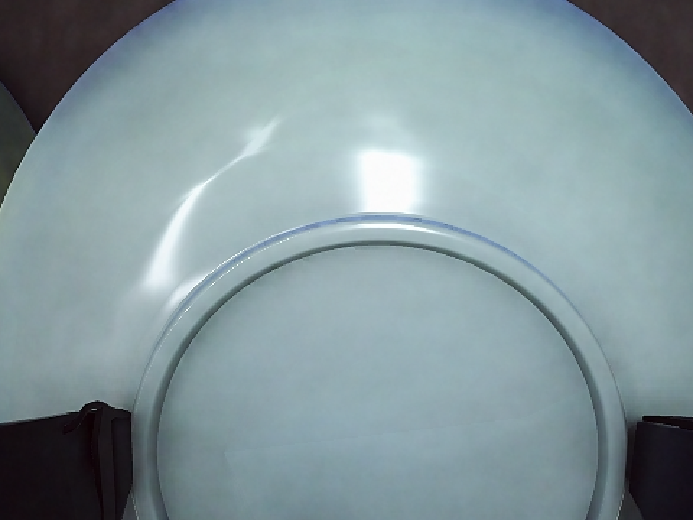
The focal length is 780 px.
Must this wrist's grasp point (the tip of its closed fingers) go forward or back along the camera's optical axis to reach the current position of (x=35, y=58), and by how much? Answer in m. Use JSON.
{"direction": "forward", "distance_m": 0.129}

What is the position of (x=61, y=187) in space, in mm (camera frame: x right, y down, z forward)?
(-39, -10, 107)

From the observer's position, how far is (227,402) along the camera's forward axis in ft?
0.316

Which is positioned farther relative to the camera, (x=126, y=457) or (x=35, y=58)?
(x=35, y=58)

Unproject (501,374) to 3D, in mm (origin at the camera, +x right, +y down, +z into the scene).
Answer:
(19, 14, 95)

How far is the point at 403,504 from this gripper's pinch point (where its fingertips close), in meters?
0.010

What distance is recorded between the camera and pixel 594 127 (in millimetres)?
101

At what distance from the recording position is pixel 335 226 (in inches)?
3.58

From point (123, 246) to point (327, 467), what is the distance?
3.8 cm

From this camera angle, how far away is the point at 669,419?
0.088m

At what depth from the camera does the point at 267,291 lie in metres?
0.094

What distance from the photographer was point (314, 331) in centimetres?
9.4

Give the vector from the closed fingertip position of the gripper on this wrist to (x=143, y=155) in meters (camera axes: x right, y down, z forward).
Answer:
(-0.030, -0.035, 0.002)

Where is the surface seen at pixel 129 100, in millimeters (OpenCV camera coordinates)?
(-30, -22, 106)

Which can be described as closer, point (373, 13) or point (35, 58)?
point (373, 13)

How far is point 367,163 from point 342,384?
0.089 ft

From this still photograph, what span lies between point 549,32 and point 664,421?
5.4 centimetres

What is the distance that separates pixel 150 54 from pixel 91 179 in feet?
0.068

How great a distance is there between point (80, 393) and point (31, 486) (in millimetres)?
31

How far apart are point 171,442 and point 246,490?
1.1cm

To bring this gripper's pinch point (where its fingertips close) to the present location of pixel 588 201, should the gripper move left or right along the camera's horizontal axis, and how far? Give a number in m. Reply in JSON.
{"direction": "right", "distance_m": 0.026}

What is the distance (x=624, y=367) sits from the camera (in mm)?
97

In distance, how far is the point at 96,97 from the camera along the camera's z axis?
0.112 metres

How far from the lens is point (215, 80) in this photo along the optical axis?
0.102 meters
